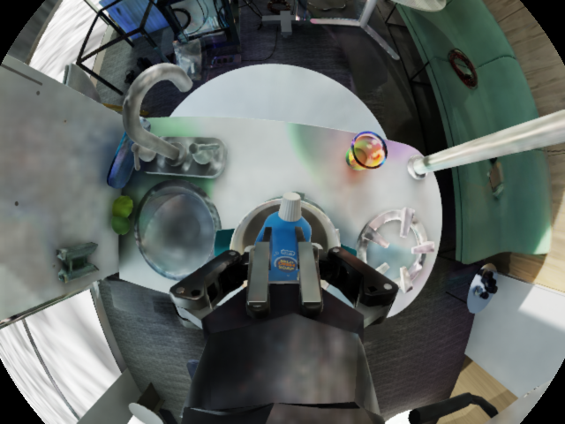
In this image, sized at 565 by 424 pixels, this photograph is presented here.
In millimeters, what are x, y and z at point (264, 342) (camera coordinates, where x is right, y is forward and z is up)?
(-6, 61, -41)

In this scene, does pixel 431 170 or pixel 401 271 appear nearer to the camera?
pixel 431 170

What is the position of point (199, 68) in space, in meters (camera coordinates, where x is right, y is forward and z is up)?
(-0.682, 1.437, 1.173)

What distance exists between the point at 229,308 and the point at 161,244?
32.4cm

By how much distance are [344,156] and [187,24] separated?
5.381ft

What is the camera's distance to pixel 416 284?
0.323 m

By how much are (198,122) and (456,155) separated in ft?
1.233

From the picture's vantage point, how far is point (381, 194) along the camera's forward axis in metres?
0.319

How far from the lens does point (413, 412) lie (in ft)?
0.166

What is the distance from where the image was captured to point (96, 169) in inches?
9.81

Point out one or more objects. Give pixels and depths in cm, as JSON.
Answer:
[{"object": "small cup", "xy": [370, 143], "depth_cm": 28.5}]

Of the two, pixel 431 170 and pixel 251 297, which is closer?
pixel 251 297

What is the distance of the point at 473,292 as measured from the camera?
119.1 cm

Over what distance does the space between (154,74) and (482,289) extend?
6.974 ft

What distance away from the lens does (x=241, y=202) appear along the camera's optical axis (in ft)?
1.050

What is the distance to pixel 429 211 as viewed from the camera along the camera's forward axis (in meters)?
0.319

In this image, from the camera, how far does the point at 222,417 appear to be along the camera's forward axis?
38mm

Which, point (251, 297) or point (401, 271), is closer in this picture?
point (251, 297)
